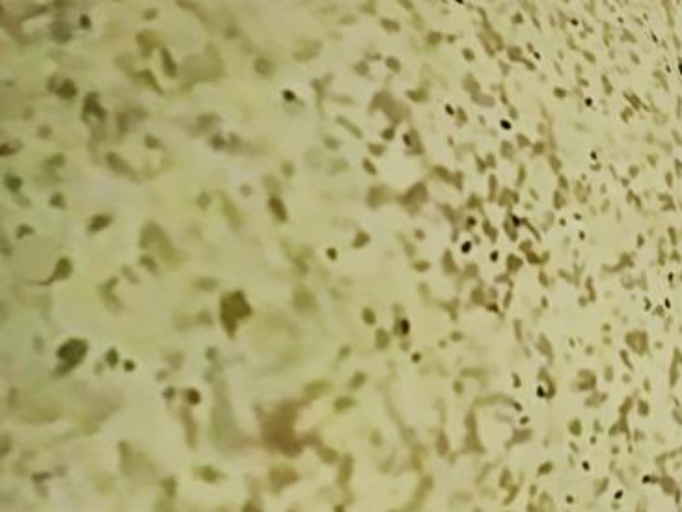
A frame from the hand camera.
Q: distance from camera to point (99, 224)? Use a full sentence.
A: The camera is separated from point (99, 224) by 19.2 centimeters.
Q: I want to know how far point (79, 458) is from the camera. Use a full sentence.
A: The z-distance from the camera to point (79, 458) is 17.9 centimeters.
Q: Please tell me the depth of point (442, 423) as seen from the camera. Use a full sentence.
A: Point (442, 423) lies at roughly 22.2 centimeters from the camera.
Q: What is the depth value of point (384, 404)? Use a full sentence.
A: From the look of it, point (384, 404) is 21.6 centimeters from the camera.
Q: distance between point (442, 423) and point (28, 162)? Use a full sentence.
A: The Euclidean distance from point (442, 423) to point (28, 162) measures 14.6 centimeters.
Q: How far apart, point to point, are point (384, 404) and point (79, 458)? Use a full sentence.
A: The Euclidean distance from point (384, 404) to point (79, 458) measures 9.0 centimeters.
